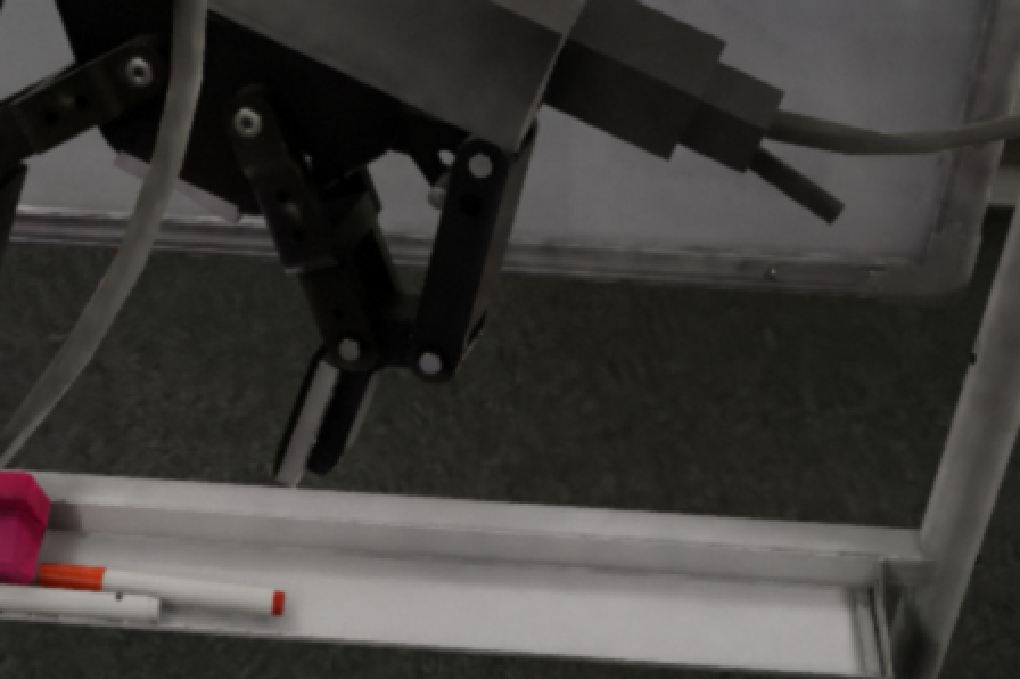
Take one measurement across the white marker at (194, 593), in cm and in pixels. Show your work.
Actual size ≈ 10.0 cm
Edge pixels: (102, 582), (284, 604)
Size in pixels = √((284 − 102)² + (604 − 582)²) = 183 px
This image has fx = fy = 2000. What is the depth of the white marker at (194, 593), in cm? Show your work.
Distance = focal length × actual size ÷ size in pixels = 2000 × 10.0 ÷ 183 = 109.3 cm
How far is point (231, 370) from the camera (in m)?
2.31
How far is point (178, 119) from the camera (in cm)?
25.8
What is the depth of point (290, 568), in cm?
111.8
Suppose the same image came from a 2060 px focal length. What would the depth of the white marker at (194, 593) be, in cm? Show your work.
Distance = focal length × actual size ÷ size in pixels = 2060 × 10.0 ÷ 183 = 112.6 cm
